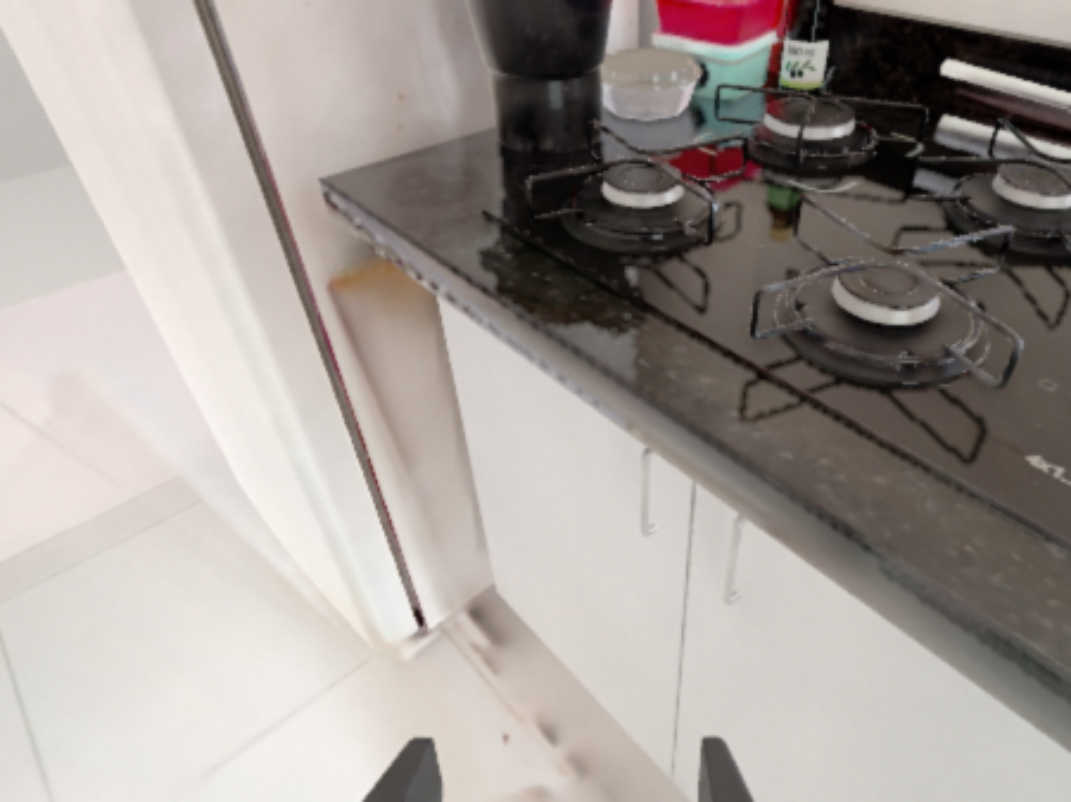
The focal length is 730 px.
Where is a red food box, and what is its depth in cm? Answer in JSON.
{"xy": [694, 22], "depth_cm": 86.7}
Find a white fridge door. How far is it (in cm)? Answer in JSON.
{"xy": [141, 124], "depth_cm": 68.0}
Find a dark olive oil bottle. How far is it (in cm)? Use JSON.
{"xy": [810, 10], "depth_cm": 83.4}
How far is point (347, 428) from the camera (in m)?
0.994
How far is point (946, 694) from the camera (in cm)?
50.1
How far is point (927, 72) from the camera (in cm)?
81.7
